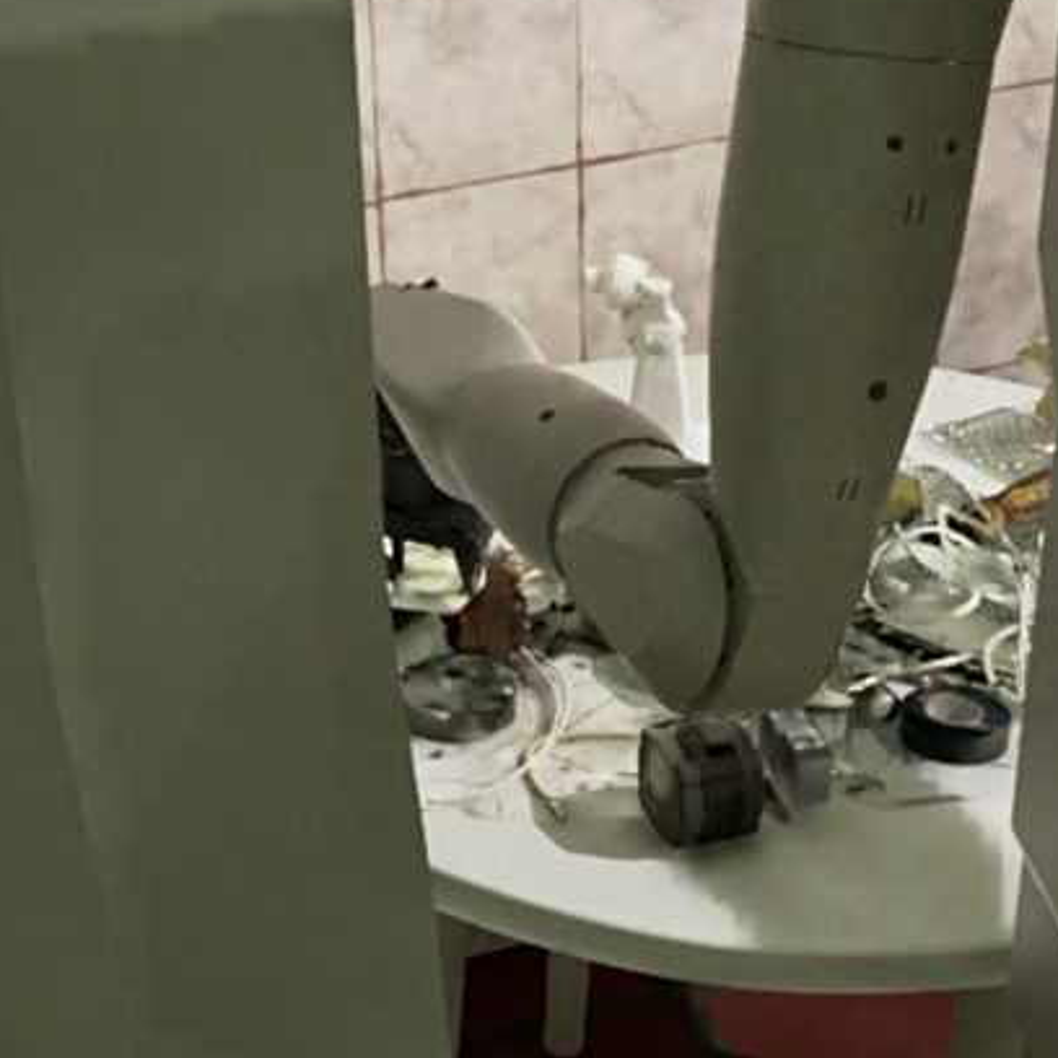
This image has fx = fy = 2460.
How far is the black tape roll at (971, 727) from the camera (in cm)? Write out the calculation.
Actual size ≈ 7.6 cm
Opposite edges: (900, 717), (1011, 732)
Size in pixels = sqrt((1011 - 900)^2 + (732 - 717)^2) = 112 px
Depth = focal length * actual size / size in pixels = 2460 * 7.6 / 112 = 166.9 cm
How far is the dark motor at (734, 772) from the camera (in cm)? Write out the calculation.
Actual size ≈ 13.2 cm
Opposite edges: (638, 792), (832, 753)
Size in pixels = sqrt((832 - 638)^2 + (792 - 753)^2) = 198 px
Depth = focal length * actual size / size in pixels = 2460 * 13.2 / 198 = 164.0 cm
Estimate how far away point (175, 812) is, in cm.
127.4
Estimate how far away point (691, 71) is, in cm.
236.6
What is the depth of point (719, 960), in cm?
154.2
